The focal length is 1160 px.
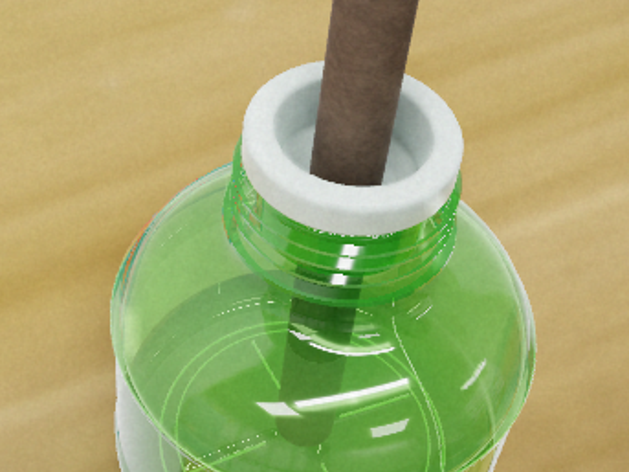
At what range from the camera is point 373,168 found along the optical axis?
0.345 ft

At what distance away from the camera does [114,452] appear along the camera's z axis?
140 mm

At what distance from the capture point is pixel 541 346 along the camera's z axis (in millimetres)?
158

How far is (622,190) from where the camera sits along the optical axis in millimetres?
179

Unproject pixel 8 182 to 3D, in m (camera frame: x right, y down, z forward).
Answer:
(-0.045, -0.008, 0.168)

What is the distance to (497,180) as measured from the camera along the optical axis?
178mm

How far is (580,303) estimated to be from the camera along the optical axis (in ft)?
0.536

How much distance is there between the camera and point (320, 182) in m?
0.100

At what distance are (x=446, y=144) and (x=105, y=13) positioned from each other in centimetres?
10.8

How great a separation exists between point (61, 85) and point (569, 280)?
84 millimetres

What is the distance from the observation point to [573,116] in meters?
0.190

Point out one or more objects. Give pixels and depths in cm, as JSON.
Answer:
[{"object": "green liquid bottle", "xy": [334, 223], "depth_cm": 10.0}]

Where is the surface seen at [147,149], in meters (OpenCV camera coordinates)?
(-0.025, -0.013, 0.175)
